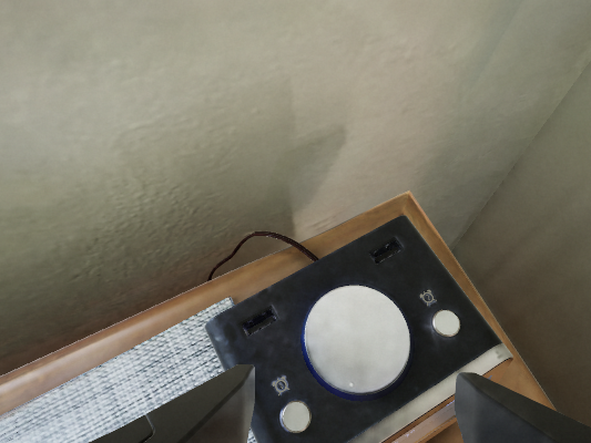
Answer this for the image: the alarm clock power cord @ (258,233) closer to the camera than the point at (210,214)? yep
closer one? the point at (468,351) / the point at (465,43)
Reply in plain English. In the depth comparison of the point at (468,351) and the point at (465,43), the closer one is the point at (468,351).
What depth does the camera see the point at (180,435) at? Reply in plain English. The camera's distance to the point at (180,435) comes out to 63 millimeters.
Quick check: how far is the point at (470,408) from the alarm clock power cord @ (258,233)? Reply in plain English. The actual distance between the point at (470,408) and the alarm clock power cord @ (258,233) is close to 176 millimeters.
